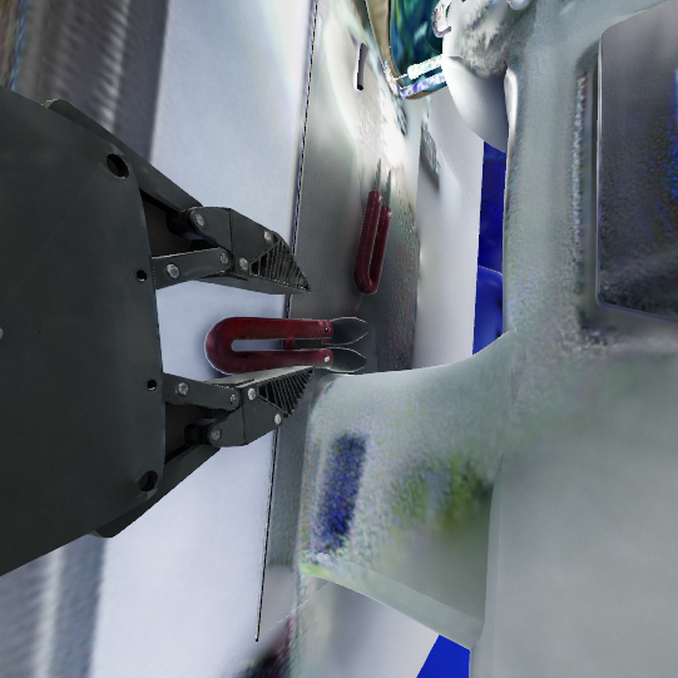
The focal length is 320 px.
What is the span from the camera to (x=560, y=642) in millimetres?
115

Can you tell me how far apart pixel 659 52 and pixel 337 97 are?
199 mm

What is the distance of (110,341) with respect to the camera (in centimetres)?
7.4

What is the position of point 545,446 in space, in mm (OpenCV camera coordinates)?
(97, 51, 132)

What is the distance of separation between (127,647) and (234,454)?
0.085 m

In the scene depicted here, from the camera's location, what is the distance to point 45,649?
5.02 inches

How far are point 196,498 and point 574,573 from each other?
0.587ft

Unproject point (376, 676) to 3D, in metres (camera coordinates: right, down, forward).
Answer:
(0.041, 0.343, 0.300)

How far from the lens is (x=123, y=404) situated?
0.249 feet

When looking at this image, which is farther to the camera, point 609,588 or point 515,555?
point 515,555

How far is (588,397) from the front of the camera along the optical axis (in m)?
0.124

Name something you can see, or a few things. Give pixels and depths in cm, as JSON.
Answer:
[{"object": "red thread snips", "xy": [217, 349], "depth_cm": 16.9}]

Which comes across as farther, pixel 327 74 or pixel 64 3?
pixel 327 74

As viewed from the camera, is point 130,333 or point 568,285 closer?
point 130,333

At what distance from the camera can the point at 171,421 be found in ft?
0.381

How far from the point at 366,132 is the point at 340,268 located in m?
0.130

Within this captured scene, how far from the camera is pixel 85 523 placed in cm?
6.8

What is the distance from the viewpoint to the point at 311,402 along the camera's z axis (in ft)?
0.764
